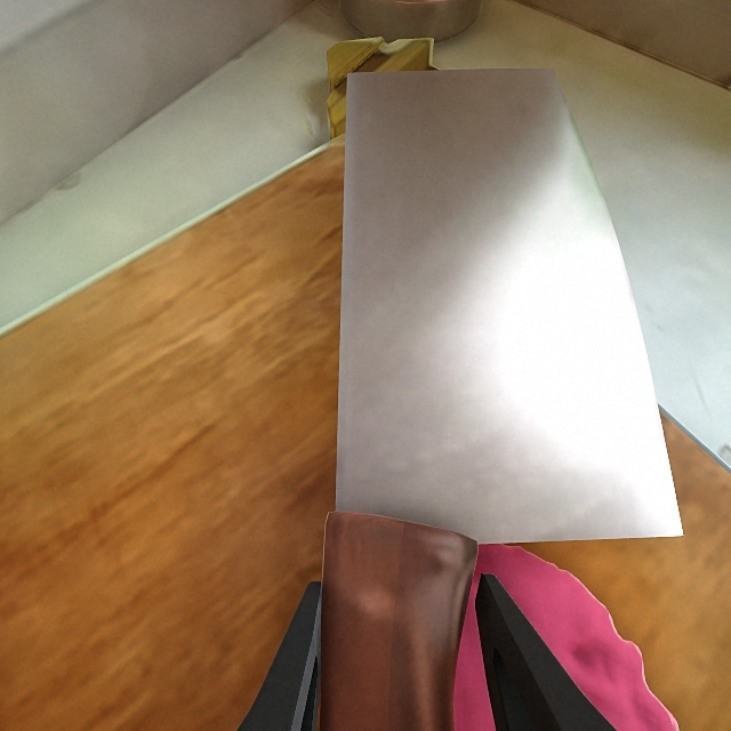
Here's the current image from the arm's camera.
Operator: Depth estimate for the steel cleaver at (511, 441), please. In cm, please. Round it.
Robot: 12
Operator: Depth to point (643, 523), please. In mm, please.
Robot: 107
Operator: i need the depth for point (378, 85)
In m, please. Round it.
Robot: 0.17
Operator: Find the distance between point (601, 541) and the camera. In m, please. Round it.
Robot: 0.15
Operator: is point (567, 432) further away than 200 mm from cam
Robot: nope
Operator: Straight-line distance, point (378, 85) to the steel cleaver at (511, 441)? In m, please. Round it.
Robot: 0.16
